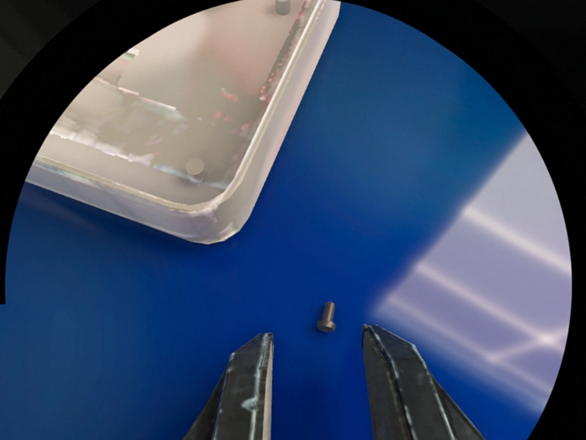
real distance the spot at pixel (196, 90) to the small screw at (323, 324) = 3.6 inches
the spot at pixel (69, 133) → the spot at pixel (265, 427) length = 4.7 inches
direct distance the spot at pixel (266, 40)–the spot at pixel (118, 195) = 3.3 inches
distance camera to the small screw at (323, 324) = 5.0 inches
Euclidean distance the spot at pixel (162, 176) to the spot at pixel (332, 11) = 3.2 inches
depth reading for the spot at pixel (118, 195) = 4.7 inches
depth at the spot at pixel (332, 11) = 6.2 inches
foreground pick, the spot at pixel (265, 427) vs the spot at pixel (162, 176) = The spot at pixel (265, 427)
